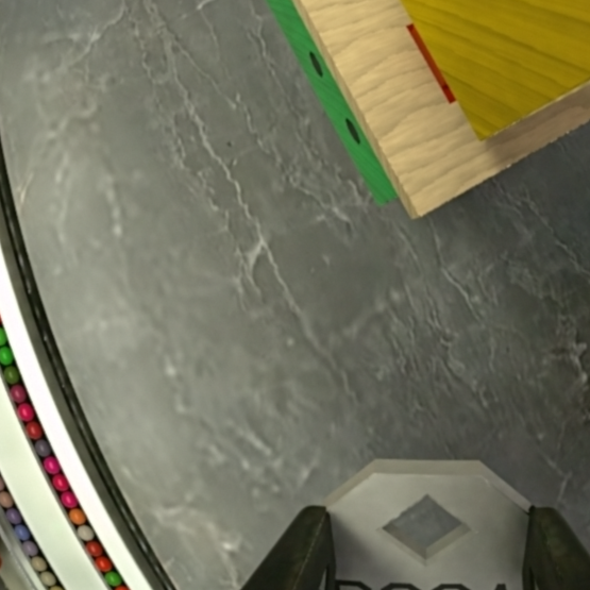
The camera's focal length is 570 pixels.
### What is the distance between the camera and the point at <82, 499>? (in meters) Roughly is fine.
0.22 meters

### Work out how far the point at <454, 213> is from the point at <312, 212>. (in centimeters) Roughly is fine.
6 centimeters

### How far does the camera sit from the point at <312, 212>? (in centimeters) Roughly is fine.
21 centimeters

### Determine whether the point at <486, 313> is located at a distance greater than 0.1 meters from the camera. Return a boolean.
true

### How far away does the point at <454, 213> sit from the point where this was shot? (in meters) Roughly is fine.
0.21 meters

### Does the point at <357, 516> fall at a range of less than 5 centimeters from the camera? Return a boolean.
false

